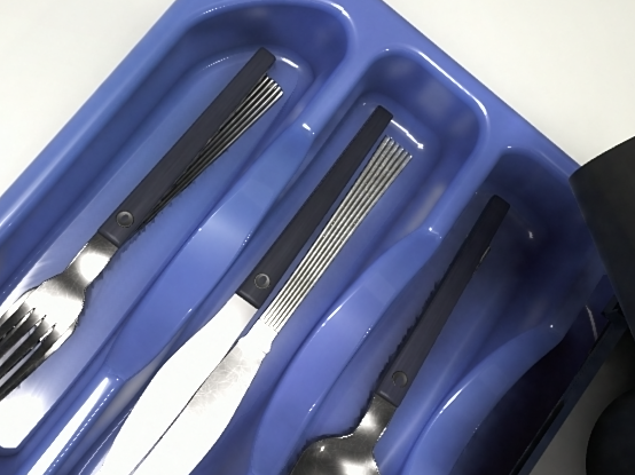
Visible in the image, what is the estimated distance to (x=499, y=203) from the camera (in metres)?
0.383

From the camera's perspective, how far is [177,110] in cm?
36.4

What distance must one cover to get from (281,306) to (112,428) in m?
0.087

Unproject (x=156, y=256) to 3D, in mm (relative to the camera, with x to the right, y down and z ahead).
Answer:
(-70, 8, 350)

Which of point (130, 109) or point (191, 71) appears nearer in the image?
point (130, 109)

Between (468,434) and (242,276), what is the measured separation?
0.412 feet

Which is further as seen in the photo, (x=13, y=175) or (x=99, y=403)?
(x=13, y=175)

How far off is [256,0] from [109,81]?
0.070 metres

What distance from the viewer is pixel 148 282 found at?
34.6cm

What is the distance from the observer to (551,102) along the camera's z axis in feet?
1.359

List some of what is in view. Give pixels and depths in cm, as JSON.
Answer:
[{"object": "knife", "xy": [194, 358], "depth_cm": 34.2}]

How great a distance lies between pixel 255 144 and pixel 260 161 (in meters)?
0.026

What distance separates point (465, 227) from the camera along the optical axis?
1.273ft

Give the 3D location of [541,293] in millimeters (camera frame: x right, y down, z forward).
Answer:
(100, 25, 361)

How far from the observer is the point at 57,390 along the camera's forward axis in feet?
1.086

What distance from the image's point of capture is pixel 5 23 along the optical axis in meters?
0.352

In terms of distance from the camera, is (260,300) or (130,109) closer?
(130,109)

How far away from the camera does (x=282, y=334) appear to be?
35.8 centimetres
